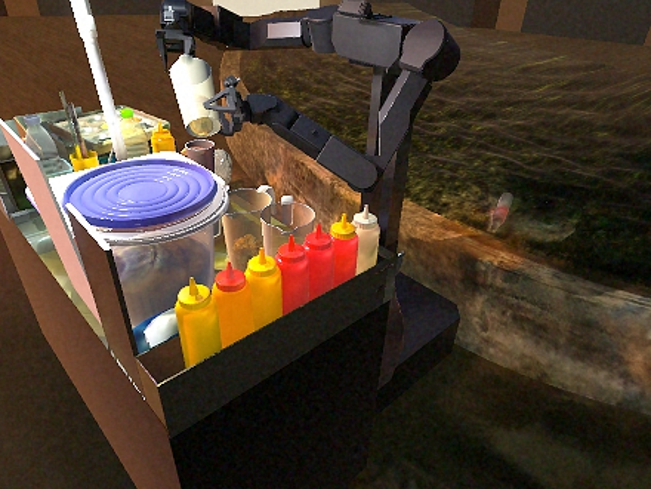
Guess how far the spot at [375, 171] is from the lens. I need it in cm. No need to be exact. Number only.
124

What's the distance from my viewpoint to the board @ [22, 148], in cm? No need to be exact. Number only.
69

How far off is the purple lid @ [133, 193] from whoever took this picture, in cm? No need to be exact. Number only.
83

